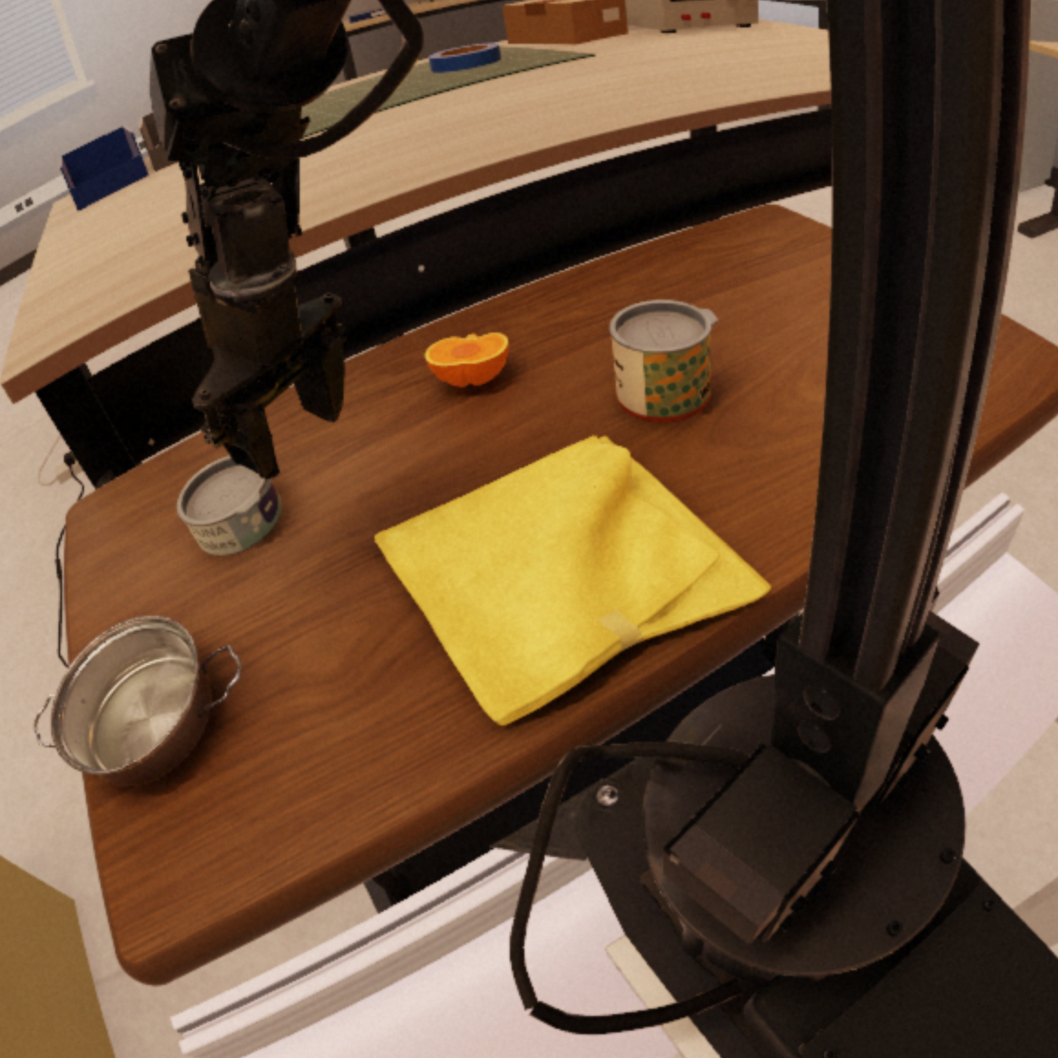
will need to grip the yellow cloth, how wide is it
About 15.4cm.

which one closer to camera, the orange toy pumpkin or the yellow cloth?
The yellow cloth.

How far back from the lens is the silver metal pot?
About 36.5cm.

